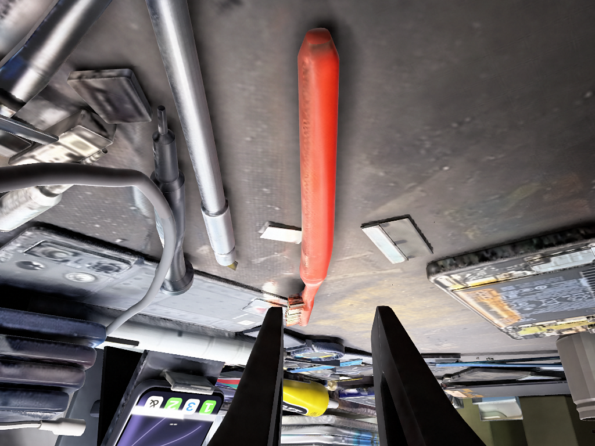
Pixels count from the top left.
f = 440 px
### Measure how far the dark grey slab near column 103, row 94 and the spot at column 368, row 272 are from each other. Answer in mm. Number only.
152

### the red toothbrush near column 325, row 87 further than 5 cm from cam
Yes

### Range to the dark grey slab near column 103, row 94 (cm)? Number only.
10.6

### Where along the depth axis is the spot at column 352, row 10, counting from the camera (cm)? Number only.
9.1

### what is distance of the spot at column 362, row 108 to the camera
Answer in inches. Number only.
4.6

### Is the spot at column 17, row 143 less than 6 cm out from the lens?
No

